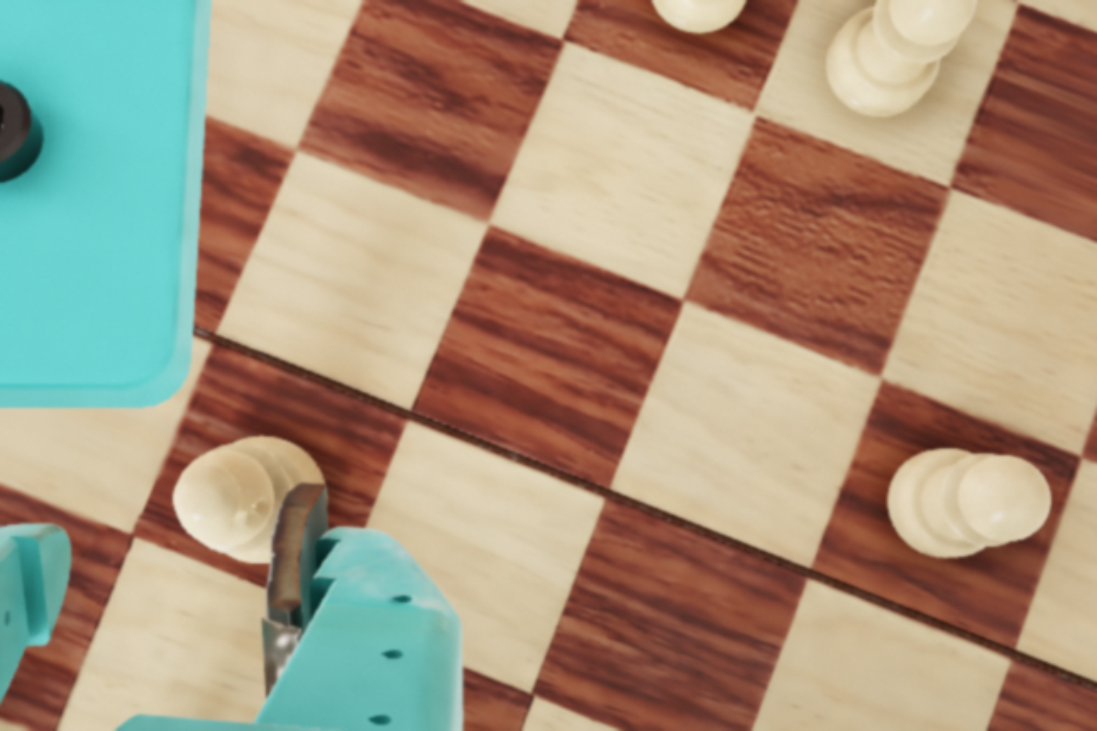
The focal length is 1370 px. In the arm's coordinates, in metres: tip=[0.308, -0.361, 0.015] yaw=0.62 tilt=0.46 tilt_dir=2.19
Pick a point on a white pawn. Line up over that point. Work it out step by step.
White pawn: at (940, 516)
Spot straight below the gripper: (320, 535)
Error right in the picture: about 0.086 m
Error up in the picture: about 0.003 m
Picture right, in the arm's axes = (cos(yaw), sin(yaw)) = (cos(0.62), sin(0.62)) = (0.814, 0.581)
Picture up, in the arm's axes = (-sin(yaw), cos(yaw)) = (-0.581, 0.814)
Move = error right * picture right + error up * picture up = 0.086 * (0.814, 0.581) + 0.003 * (-0.581, 0.814) = (0.068, 0.052) m
Goal = tip + move = (0.308, -0.361) + (0.068, 0.052) = (0.376, -0.309) m
Length of the move = sqrt(0.068^2 + 0.052^2) = 0.086 m
Lined up before the move (within 0.02 m)? 0.086 >= 0.02, so no
